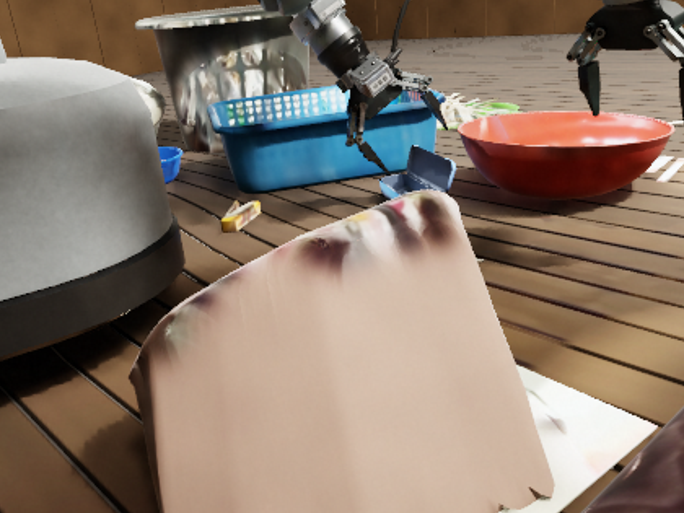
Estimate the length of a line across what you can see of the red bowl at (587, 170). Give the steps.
Physical size: about 24.5 cm
Edge pixels: (469, 155), (659, 155)
Apparent size = 659 - 469 = 190 px
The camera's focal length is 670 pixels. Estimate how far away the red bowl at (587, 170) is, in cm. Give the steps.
Distance = focal length * physical size / apparent size = 670 * 24.5 / 190 = 86.4 cm
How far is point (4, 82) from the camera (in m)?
0.546
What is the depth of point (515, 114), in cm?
110.6
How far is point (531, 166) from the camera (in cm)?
88.2
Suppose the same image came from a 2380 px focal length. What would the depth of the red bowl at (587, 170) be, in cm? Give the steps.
Distance = focal length * physical size / apparent size = 2380 * 24.5 / 190 = 306.9 cm
